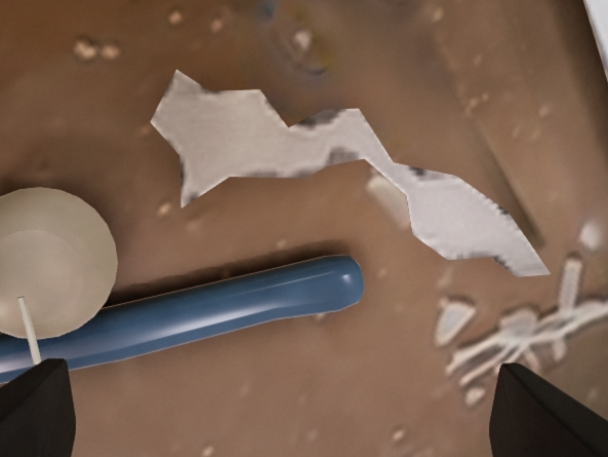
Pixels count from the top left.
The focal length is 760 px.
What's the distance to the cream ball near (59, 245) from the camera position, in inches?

Looks like 6.3 inches.

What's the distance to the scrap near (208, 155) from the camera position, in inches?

Looks like 7.6 inches.

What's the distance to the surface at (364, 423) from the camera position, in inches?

Looks like 8.6 inches.

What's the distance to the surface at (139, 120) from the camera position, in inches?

Looks like 7.4 inches.

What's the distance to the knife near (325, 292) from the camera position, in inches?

Looks like 7.7 inches.

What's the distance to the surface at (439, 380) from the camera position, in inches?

Looks like 8.7 inches.

